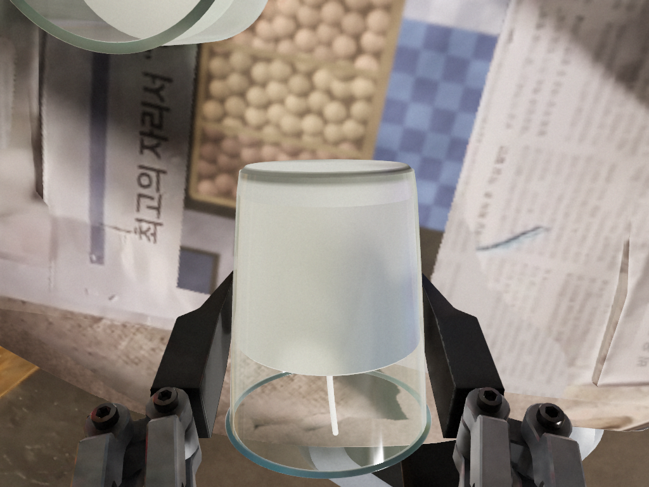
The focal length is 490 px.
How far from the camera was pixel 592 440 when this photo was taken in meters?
0.72

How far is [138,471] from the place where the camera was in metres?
0.12

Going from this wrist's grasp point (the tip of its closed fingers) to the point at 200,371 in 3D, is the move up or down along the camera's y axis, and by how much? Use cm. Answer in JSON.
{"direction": "down", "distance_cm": 2.3}

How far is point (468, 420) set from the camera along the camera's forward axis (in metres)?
0.12

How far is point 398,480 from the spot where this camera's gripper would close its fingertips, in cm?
70.1

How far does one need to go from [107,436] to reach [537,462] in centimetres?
9.0

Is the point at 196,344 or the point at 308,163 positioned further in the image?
the point at 308,163

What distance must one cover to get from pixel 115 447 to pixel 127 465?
0.54 inches

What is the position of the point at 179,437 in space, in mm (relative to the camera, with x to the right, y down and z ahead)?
(-31, 41, 104)

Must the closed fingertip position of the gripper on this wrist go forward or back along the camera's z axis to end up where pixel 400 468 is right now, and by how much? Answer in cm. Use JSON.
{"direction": "forward", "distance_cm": 58.2}

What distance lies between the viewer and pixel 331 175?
4.93 inches

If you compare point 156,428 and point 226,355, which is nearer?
point 156,428

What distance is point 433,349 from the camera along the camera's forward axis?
144mm

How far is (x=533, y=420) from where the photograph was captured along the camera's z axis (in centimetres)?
11.1

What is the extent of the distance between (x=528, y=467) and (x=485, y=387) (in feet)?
0.07

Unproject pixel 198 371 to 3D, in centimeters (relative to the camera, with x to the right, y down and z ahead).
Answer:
(-3.2, 3.2, 12.5)

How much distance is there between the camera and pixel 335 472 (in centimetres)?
13.6

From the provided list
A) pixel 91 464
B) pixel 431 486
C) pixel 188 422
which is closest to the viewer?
pixel 91 464

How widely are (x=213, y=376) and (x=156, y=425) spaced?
0.109ft

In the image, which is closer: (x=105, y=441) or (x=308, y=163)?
(x=105, y=441)

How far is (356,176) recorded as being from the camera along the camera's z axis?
0.13 metres

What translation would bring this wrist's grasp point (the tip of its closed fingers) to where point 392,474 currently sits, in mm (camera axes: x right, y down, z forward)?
(105, 349, 587)

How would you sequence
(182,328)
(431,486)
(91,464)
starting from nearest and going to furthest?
1. (91,464)
2. (182,328)
3. (431,486)

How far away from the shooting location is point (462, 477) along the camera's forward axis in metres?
0.12

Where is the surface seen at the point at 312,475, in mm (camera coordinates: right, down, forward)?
(-3, 64, 136)

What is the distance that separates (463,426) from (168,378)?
0.241 ft

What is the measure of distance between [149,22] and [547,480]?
162 millimetres
